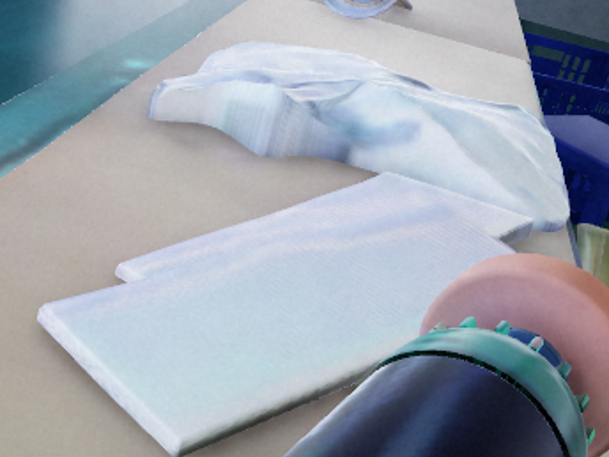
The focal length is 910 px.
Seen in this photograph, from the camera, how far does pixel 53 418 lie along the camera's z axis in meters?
0.364

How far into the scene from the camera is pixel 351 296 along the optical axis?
19.07 inches

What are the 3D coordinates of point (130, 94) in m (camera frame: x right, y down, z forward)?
(-0.142, -0.109, 0.736)

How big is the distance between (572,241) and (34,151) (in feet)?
1.307

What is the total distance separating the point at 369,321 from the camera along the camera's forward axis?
0.470 meters

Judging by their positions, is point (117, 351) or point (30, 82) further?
point (30, 82)

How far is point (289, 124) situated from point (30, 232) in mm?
247

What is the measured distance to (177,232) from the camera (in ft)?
1.765

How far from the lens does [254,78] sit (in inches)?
28.61

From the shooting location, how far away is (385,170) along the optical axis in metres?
0.713

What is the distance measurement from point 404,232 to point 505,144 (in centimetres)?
20.6

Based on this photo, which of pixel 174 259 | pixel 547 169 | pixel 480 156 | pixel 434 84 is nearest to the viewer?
pixel 174 259

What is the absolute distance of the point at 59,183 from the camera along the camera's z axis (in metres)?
0.558

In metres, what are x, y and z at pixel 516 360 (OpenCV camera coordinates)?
(0.056, 0.035, 0.248)

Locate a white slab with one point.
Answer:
(248, 309)

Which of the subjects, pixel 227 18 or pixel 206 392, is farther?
pixel 227 18

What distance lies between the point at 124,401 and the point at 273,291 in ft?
0.376

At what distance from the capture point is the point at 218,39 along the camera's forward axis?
3.147 ft
